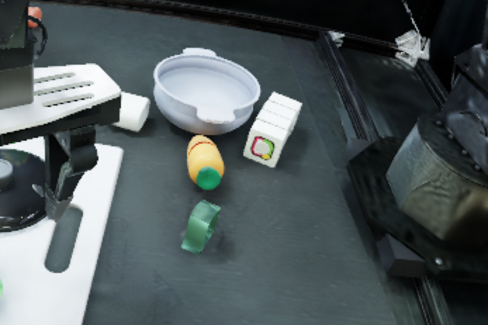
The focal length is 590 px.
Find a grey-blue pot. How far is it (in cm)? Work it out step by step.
Pixel: (225, 92)
Edges: (156, 68), (248, 117)
Apparent size = √((248 - 156)² + (117 - 68)²) = 104 px
True size ≈ 12.0 cm
Distance from the camera = focal length · true size / apparent size = 590 · 12.0 / 104 = 68.1 cm
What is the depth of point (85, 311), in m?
0.468
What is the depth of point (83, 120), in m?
0.386
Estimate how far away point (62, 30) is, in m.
0.790
